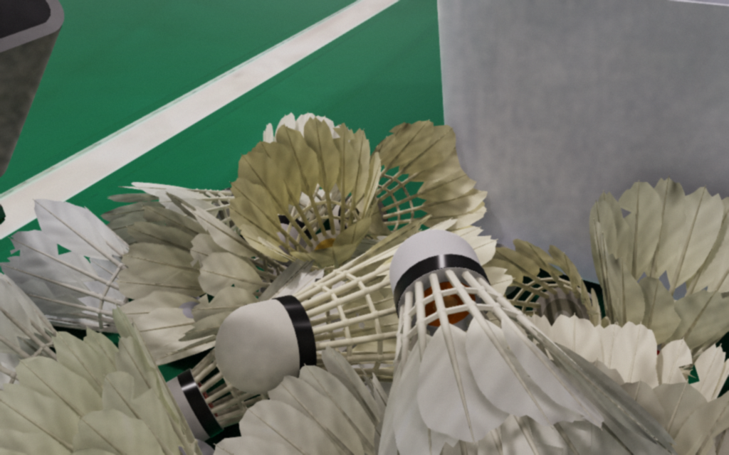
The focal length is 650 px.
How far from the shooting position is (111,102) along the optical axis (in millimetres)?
513

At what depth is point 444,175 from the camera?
1.015 ft

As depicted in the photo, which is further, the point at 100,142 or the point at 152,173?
the point at 100,142

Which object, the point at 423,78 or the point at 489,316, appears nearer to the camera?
the point at 489,316

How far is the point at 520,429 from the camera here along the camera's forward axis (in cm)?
16.1

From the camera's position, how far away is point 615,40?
0.735 ft

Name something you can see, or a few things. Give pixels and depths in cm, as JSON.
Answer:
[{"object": "cream shuttlecock", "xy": [271, 163], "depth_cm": 27.1}]

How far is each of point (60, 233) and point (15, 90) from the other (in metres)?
0.095

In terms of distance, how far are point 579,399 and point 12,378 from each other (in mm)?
197

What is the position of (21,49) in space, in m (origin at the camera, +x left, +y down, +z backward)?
(0.093, -0.048, -0.176)

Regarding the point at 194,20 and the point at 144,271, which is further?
the point at 194,20

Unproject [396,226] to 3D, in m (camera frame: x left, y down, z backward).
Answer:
(-0.016, -0.001, -0.328)

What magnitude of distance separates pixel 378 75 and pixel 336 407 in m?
0.406

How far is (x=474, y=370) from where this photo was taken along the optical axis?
0.407 ft

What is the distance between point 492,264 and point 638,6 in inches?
3.87

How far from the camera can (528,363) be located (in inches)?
4.92

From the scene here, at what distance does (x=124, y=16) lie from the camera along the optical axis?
0.704 m

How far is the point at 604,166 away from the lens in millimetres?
257
